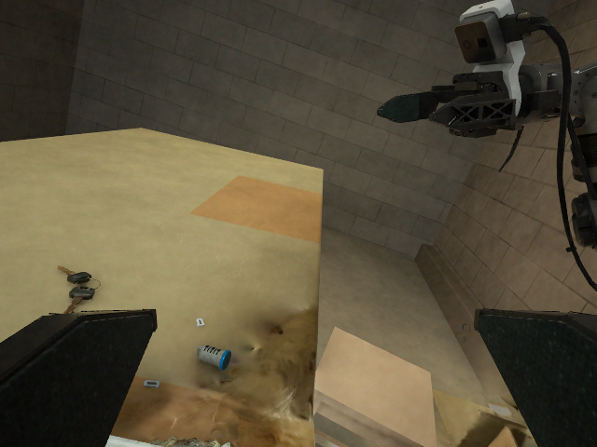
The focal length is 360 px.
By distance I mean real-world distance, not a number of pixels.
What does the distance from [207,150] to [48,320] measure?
1.302 m

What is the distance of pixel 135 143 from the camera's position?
1137mm

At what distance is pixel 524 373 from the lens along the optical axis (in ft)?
0.240

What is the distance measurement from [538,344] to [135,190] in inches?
29.31

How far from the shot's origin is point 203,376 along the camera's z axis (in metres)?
0.300

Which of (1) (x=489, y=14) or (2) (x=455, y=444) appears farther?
(2) (x=455, y=444)

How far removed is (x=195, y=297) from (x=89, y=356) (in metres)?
0.356

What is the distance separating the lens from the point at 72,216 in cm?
53.7

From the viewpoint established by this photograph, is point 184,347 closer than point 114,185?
Yes

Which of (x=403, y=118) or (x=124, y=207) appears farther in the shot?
(x=124, y=207)

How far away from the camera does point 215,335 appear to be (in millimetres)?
352

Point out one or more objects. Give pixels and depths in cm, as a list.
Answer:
- stool [373, 381]: 88.7 cm
- blue faced lock cylinder [221, 358]: 30.4 cm

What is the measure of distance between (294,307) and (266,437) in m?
0.180

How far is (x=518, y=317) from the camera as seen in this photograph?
77 millimetres

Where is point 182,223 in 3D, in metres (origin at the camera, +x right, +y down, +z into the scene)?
(-0.194, -0.001, 0.605)

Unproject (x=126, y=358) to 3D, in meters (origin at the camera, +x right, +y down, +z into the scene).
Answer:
(-0.037, 0.029, 0.078)

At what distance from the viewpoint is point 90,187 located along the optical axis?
671 mm

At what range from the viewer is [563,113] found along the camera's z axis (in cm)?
34.2
